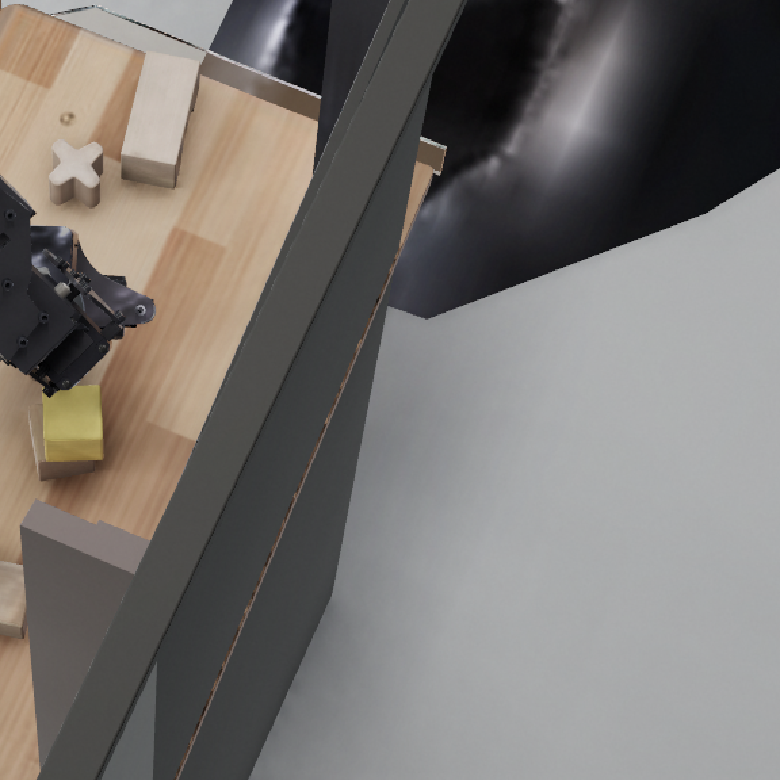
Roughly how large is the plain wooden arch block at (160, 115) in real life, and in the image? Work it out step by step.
Actual span ≈ 6.7 cm
Opposite edges: (144, 184), (175, 55)
Span in pixels = √((175 - 144)² + (184 - 55)²) = 133 px
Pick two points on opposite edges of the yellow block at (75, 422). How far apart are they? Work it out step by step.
Actual span ≈ 2.8 cm
Opposite edges: (43, 424), (102, 422)
Span in pixels = √((102 - 43)² + (424 - 422)²) = 59 px
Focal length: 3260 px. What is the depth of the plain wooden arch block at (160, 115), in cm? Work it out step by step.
Distance = focal length · actual span / span in pixels = 3260 · 6.7 / 133 = 164.2 cm
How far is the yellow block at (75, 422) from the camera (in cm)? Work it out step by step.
Distance = focal length · actual span / span in pixels = 3260 · 2.8 / 59 = 154.7 cm
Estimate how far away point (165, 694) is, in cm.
135.0
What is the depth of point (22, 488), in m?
1.584
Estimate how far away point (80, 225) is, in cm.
163.8
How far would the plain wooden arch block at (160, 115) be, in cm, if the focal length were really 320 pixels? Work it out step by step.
Distance = focal length · actual span / span in pixels = 320 · 6.7 / 133 = 16.1 cm
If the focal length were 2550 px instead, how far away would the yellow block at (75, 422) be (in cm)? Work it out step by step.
Distance = focal length · actual span / span in pixels = 2550 · 2.8 / 59 = 121.0 cm
